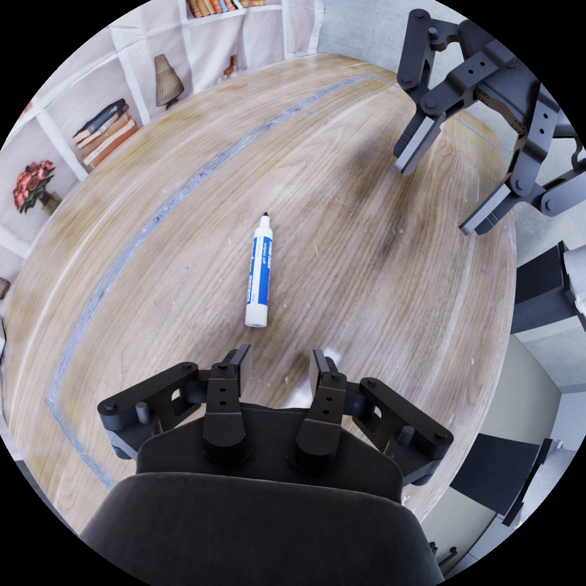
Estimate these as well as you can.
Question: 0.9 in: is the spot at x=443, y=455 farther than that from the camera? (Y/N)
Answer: Y

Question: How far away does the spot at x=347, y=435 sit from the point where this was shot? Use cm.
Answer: It's 7 cm away.

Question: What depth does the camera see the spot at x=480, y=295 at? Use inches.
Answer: The depth is 9 in.

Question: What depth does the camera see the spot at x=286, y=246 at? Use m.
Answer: I'd estimate 0.22 m.

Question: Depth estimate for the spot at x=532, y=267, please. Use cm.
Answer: 38 cm, roughly.

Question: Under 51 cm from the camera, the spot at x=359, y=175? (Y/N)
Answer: Y

